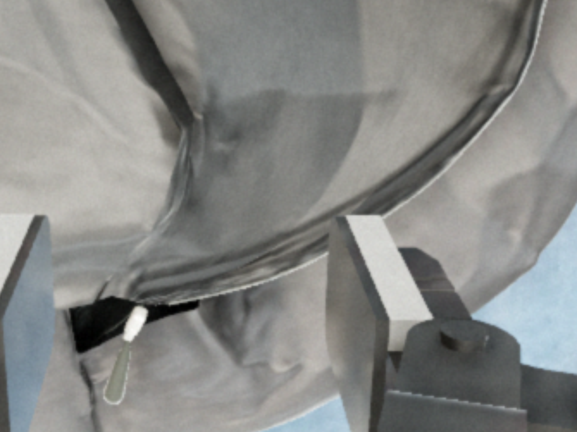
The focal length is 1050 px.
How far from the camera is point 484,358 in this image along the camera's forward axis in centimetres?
11.2

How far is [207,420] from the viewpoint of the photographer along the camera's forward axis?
338mm

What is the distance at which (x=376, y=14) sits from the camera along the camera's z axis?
11.48 inches

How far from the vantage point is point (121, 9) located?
26.8 cm

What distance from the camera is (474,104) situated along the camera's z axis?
0.970 feet

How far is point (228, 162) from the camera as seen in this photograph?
291 millimetres

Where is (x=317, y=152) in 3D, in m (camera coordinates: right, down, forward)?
(0.008, -0.018, 0.299)

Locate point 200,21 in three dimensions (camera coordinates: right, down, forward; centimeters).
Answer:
(-2.3, -5.1, 27.4)

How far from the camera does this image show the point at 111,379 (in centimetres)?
30.6

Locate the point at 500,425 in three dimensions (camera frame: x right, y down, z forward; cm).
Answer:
(1.8, 1.8, 9.0)

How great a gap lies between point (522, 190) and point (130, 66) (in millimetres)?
129

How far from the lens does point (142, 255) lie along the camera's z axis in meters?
0.29

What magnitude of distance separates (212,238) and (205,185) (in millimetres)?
18

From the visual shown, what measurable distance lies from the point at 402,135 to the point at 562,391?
0.19m

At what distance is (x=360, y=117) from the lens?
0.30 meters

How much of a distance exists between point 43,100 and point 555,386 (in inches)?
7.18
